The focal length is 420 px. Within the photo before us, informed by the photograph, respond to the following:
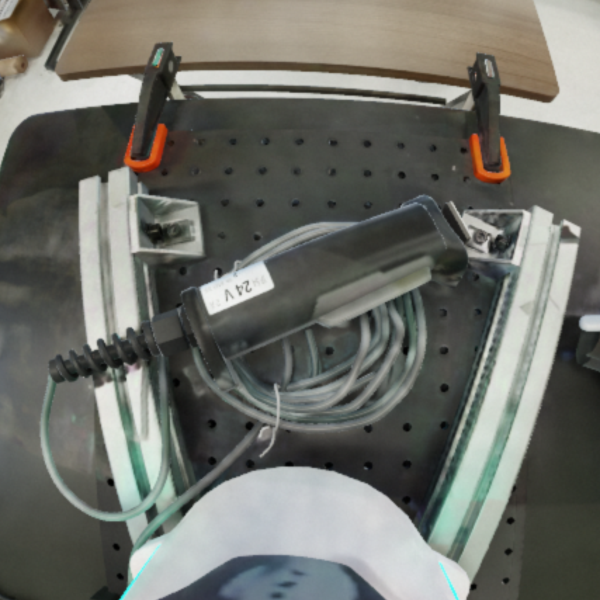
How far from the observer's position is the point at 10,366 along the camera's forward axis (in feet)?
0.95

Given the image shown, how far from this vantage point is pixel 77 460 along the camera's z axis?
10.78 inches

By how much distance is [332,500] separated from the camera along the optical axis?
0.18 meters

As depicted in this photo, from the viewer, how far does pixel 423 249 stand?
226 mm

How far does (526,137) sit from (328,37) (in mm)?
248

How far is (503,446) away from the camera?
216mm

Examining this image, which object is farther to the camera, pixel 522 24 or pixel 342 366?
pixel 522 24

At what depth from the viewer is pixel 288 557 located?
0.393ft

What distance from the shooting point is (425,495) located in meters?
0.25

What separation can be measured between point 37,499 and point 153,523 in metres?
0.15

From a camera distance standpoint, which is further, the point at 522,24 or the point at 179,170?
the point at 522,24

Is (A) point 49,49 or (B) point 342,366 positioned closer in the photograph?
(B) point 342,366

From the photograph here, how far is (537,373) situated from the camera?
0.22 metres

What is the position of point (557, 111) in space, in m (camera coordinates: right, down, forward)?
(0.871, -0.643, 1.148)

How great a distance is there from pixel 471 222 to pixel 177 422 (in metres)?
0.24

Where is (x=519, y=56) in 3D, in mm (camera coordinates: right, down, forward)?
(254, -288, 391)

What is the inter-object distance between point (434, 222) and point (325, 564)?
0.19 meters
